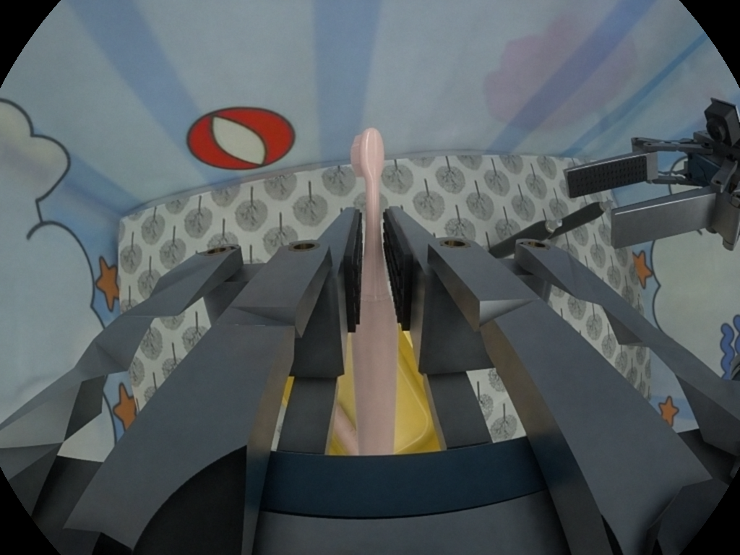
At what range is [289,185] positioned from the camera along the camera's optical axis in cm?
39.6

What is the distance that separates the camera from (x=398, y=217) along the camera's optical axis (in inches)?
4.06

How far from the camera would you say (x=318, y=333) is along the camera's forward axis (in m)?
0.052

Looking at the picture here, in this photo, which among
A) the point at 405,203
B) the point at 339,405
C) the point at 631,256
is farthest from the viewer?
the point at 631,256

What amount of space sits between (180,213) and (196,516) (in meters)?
0.473

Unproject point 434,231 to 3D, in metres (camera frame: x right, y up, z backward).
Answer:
(0.094, 0.067, -0.407)

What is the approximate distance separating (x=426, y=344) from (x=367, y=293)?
0.076 meters

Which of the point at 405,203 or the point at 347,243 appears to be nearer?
the point at 347,243

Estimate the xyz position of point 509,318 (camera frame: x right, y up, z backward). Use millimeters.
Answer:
(14, -4, -26)

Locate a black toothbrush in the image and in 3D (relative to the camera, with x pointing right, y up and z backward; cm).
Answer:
(587, 212), at (31.3, 9.3, -32.1)

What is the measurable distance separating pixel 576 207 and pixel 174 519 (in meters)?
0.630

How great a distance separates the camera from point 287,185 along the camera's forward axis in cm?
39.6

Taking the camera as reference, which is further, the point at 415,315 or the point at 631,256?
the point at 631,256

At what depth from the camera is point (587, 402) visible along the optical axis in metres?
0.015

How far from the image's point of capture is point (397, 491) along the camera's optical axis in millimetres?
15

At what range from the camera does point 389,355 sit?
13.5 centimetres

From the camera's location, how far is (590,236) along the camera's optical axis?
17.56 inches

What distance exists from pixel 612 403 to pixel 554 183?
58.9cm
